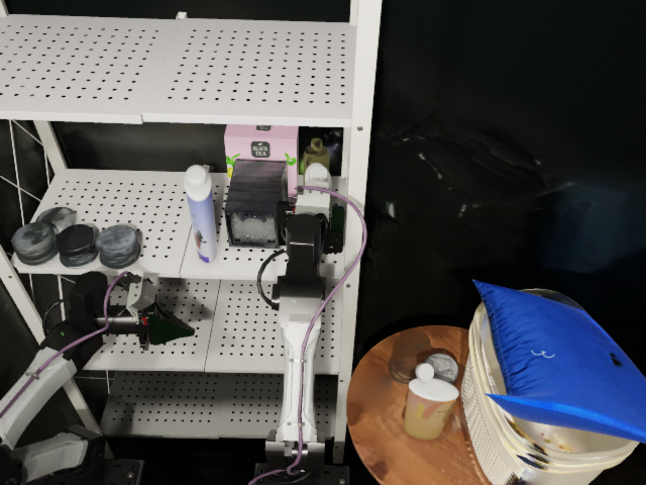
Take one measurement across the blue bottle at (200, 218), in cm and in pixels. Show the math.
Actual size ≈ 21.0 cm
Edges: (195, 164), (205, 262)
Size in the image = sqrt((205 - 195)^2 + (262 - 164)^2) = 99 px
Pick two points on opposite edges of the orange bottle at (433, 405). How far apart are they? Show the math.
Actual size ≈ 10.5 cm
Edges: (407, 394), (450, 413)
Size in the image = sqrt((450 - 407)^2 + (413 - 394)^2) = 47 px
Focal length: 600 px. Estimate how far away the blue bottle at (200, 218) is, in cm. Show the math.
Distance = focal length * actual size / size in the image = 600 * 21.0 / 99 = 127.3 cm
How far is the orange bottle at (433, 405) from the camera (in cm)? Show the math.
Distance = focal length * actual size / size in the image = 600 * 10.5 / 47 = 134.0 cm
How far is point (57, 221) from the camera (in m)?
1.334
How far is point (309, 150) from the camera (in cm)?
133.2
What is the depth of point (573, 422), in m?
1.072
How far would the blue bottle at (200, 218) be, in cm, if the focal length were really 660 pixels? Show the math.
Distance = focal length * actual size / size in the image = 660 * 21.0 / 99 = 140.0 cm
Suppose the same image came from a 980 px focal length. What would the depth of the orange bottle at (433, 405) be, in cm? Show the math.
Distance = focal length * actual size / size in the image = 980 * 10.5 / 47 = 218.9 cm
